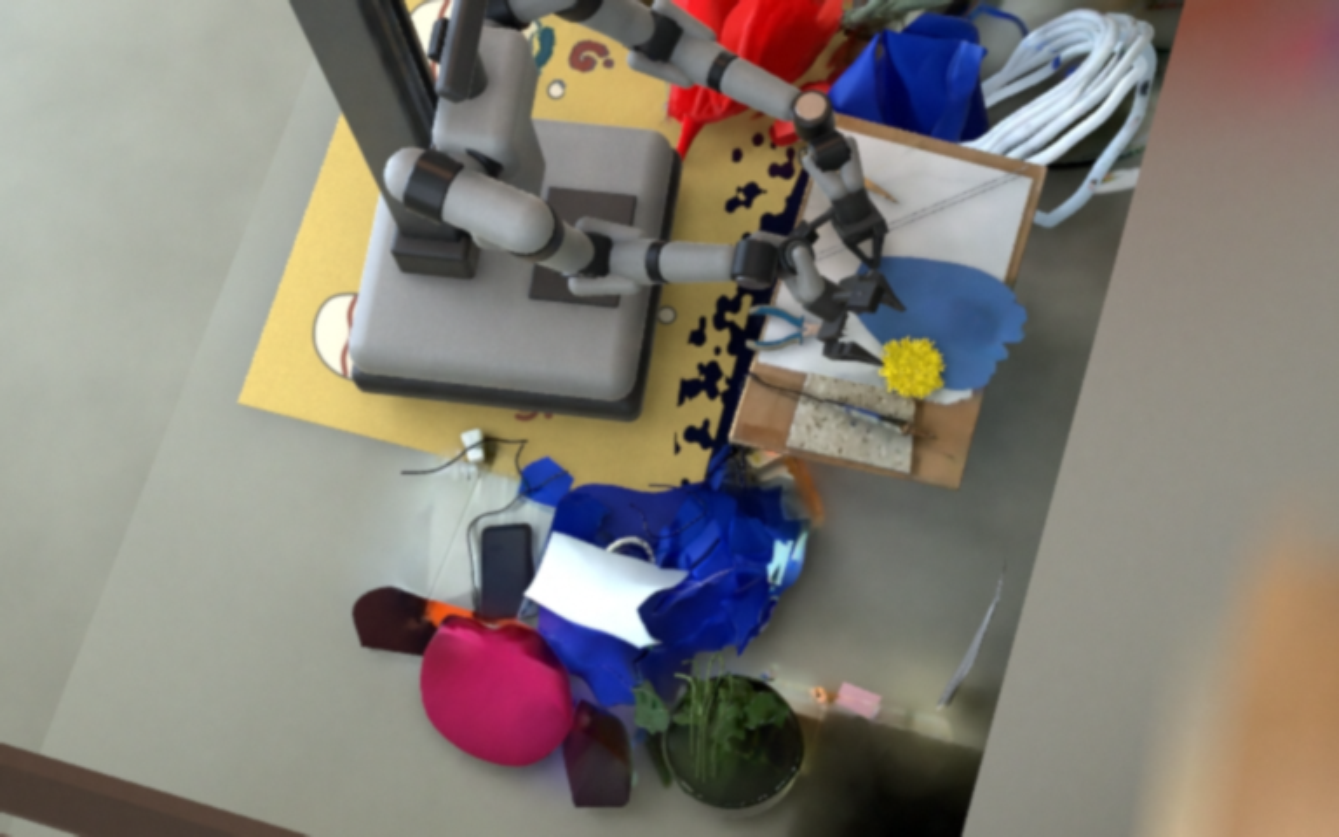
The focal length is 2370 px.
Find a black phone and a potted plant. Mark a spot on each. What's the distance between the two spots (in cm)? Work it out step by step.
Black phone: at (502, 550), depth ≈ 387.7 cm
Potted plant: at (757, 736), depth ≈ 365.8 cm
Gap in the image plane ≈ 49.2 cm
Depth gap = 387.7 - 365.8 = 21.9 cm
Distance = √(gap in the image plane² + depth gap²) = √(49.2² + 21.9²) = 53.9 cm
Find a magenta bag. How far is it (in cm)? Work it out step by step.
Location: (502, 707)
Edge pixels: (420, 680), (573, 704)
Size in pixels = √((573 - 420)² + (704 - 680)²) = 155 px
Actual size ≈ 25.1 cm
Distance = focal length × actual size / size in pixels = 2370 × 25.1 / 155 = 383.8 cm
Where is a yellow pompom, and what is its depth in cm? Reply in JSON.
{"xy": [907, 377], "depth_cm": 356.5}
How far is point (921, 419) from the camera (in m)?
3.578
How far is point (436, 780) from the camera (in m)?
3.769
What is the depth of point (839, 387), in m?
3.596
